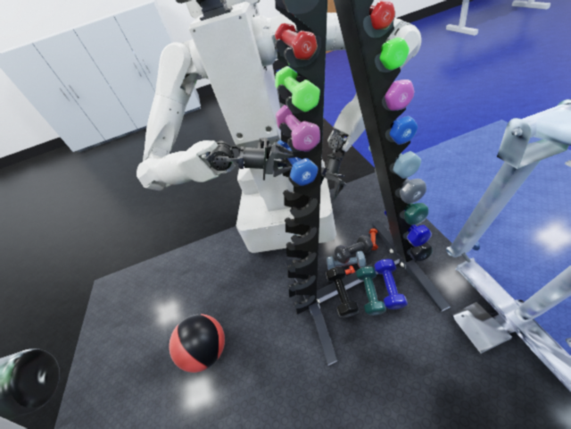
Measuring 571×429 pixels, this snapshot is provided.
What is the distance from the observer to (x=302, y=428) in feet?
3.300

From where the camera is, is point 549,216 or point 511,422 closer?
point 511,422

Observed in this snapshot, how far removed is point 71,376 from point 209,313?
0.700 m

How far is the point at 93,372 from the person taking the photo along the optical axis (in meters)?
1.349

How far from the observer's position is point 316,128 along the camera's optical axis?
2.289ft

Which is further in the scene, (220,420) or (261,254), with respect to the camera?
(261,254)

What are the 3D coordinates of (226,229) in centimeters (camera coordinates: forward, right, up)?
(184.3, -38.5, -9.6)

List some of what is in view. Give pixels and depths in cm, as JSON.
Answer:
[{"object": "blue hex dumbbell", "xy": [408, 126], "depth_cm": 77.5}, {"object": "red dumbbell", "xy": [289, 37], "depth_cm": 62.2}, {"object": "grey hex dumbbell", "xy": [407, 194], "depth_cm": 93.5}, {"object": "purple dumbbell", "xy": [301, 130], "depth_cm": 68.7}]

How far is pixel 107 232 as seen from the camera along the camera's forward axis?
6.969 feet

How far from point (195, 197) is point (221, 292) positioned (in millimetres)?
934

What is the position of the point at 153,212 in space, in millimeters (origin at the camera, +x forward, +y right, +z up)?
(2172, -1007, 17)

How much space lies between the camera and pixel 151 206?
2.233m

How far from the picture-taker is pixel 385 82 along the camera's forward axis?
2.350 ft

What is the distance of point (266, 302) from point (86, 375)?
913 mm

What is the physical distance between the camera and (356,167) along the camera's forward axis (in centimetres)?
198.0

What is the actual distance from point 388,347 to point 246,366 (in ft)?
1.934

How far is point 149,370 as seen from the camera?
1.290m
